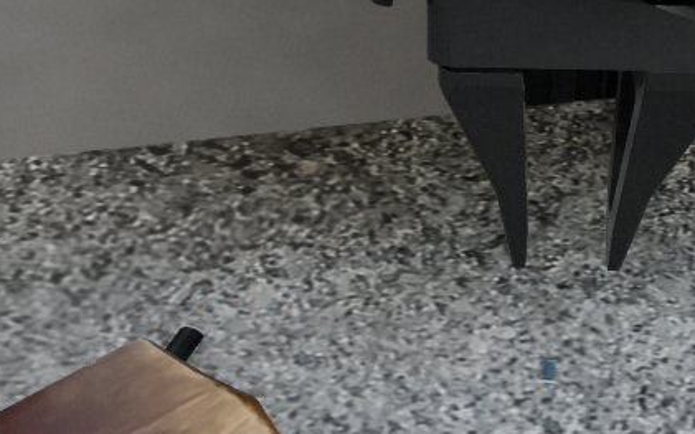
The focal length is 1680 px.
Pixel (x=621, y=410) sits forty-eight centimetres from the camera.
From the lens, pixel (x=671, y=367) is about fifty centimetres away.
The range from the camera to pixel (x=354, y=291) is fifty-three centimetres.
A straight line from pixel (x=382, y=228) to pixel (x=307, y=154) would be five centimetres long.
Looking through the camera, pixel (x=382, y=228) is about fifty-five centimetres away.
